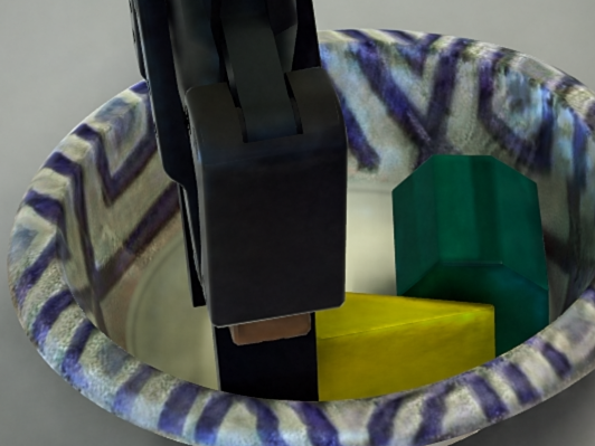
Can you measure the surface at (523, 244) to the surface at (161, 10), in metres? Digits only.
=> 0.125
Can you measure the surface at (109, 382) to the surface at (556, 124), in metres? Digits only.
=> 0.134
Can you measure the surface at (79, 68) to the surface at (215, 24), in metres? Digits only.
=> 0.230
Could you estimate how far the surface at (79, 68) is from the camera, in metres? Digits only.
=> 0.712
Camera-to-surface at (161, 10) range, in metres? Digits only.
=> 0.507
